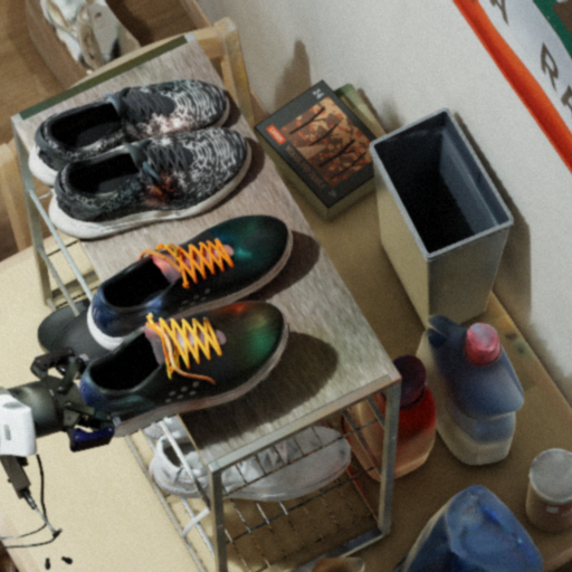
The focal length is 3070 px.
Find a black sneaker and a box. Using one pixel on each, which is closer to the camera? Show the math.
Black sneaker: at (165, 189), depth ≈ 430.8 cm
Box: at (304, 150), depth ≈ 506.0 cm
Compare the depths: 430.8 < 506.0
Closer to the camera: black sneaker
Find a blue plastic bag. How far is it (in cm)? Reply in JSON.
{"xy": [491, 565], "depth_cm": 468.9}
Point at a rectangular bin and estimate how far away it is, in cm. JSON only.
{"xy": [431, 160], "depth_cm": 485.4}
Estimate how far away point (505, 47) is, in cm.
430.9
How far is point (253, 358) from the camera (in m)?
4.16
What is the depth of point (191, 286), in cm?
422.7
